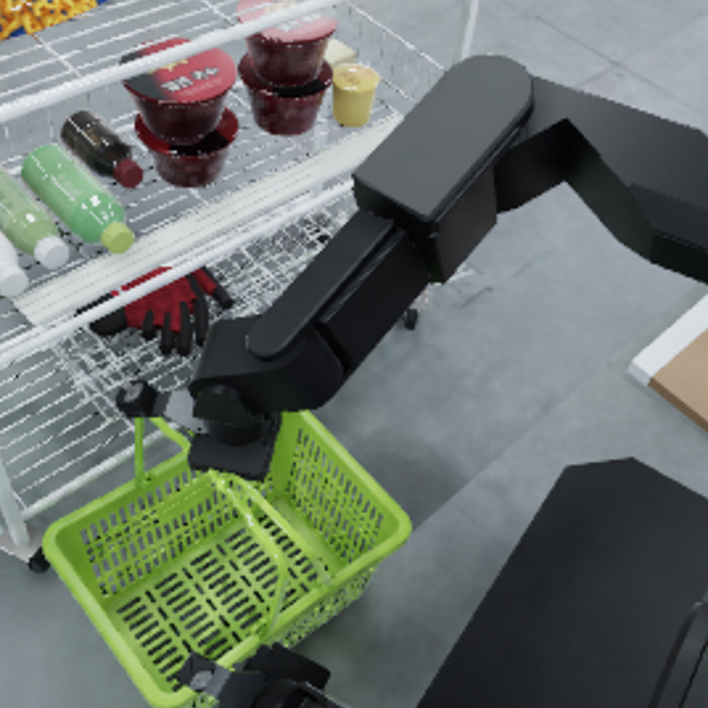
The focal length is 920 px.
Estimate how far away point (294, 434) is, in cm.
119.0
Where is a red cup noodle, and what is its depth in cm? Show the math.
Position in the image: (305, 104)
Endpoints: (246, 93), (322, 99)
Apparent size = √((322 − 246)² + (99 − 93)²) = 76 px
Actual size ≈ 9.6 cm
Distance from the camera = focal length × actual size / apparent size = 920 × 9.6 / 76 = 116.2 cm
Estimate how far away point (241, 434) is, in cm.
78.1
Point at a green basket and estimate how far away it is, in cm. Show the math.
Position in the image: (392, 534)
Endpoints: (92, 623), (335, 441)
Apparent size = √((335 − 92)² + (623 − 441)²) = 304 px
Actual size ≈ 34.3 cm
Distance from the camera = focal length × actual size / apparent size = 920 × 34.3 / 304 = 103.8 cm
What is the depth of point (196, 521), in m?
1.183
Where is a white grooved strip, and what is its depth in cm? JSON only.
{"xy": [154, 247], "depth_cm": 103.9}
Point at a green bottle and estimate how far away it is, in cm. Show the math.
Position in the image: (83, 210)
Endpoints: (53, 212), (90, 174)
Apparent size = √((90 − 53)² + (212 − 174)²) = 53 px
Actual size ≈ 5.9 cm
Distance from the camera = focal length × actual size / apparent size = 920 × 5.9 / 53 = 102.4 cm
